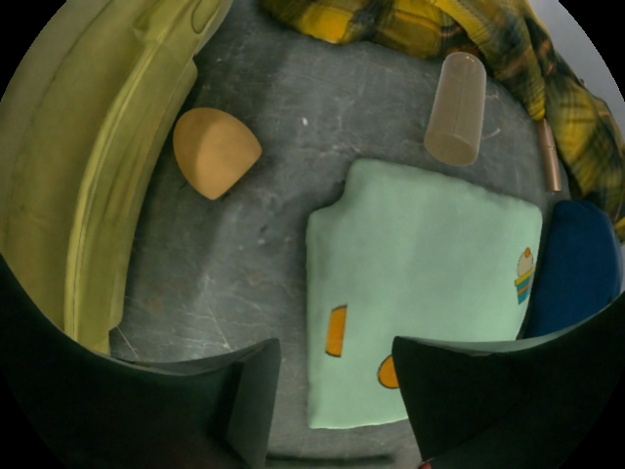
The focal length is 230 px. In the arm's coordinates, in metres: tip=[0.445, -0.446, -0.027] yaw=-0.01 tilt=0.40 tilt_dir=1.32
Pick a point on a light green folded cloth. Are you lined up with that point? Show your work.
Light green folded cloth: pixel (405, 263)
Where the gripper would land: (324, 311)
Offset right in the image ≈ 0.048 m
Offset up in the image ≈ 0.026 m
Image right, in the arm's axes = (cos(yaw), sin(yaw)) = (cos(-0.01), sin(-0.01)) = (1.000, -0.010)
Image up, in the arm's axes = (-sin(yaw), cos(yaw)) = (0.010, 1.000)
Move = offset right · image right + offset up · image up = 0.048 · (1.000, -0.010) + 0.026 · (0.010, 1.000) = (0.048, 0.026) m
Goal = tip + move = (0.445, -0.446) + (0.048, 0.026) = (0.493, -0.420) m
Length of the move = √(0.048² + 0.026²) = 0.055 m
Lined up (within 0.02 m)? 0.055 ≥ 0.02, so no
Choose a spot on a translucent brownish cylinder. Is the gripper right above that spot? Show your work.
Translucent brownish cylinder: pixel (451, 130)
Where the gripper would land: (324, 311)
Offset right in the image ≈ 0.069 m
Offset up in the image ≈ 0.102 m
Image right, in the arm's axes = (cos(yaw), sin(yaw)) = (cos(-0.01), sin(-0.01)) = (1.000, -0.010)
Image up, in the arm's axes = (-sin(yaw), cos(yaw)) = (0.010, 1.000)
Move = offset right · image right + offset up · image up = 0.069 · (1.000, -0.010) + 0.102 · (0.010, 1.000) = (0.070, 0.101) m
Goal = tip + move = (0.445, -0.446) + (0.070, 0.101) = (0.515, -0.345) m
Length of the move = √(0.070² + 0.101²) = 0.123 m
Lined up (within 0.02 m)? 0.123 ≥ 0.02, so no
